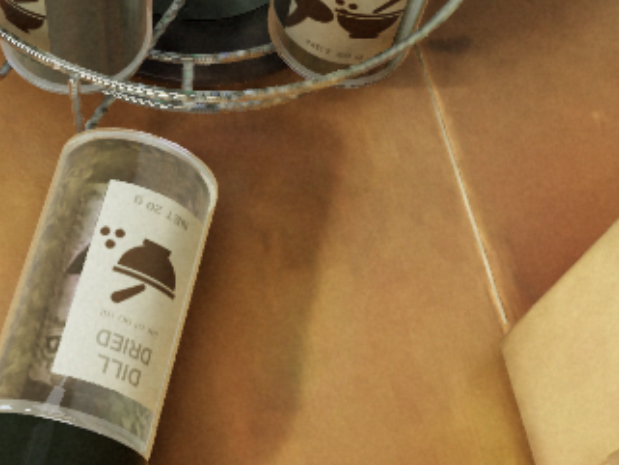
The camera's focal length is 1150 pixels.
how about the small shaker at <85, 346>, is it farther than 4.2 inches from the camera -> Yes.
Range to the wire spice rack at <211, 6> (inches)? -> 14 inches.
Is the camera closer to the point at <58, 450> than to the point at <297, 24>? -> Yes.
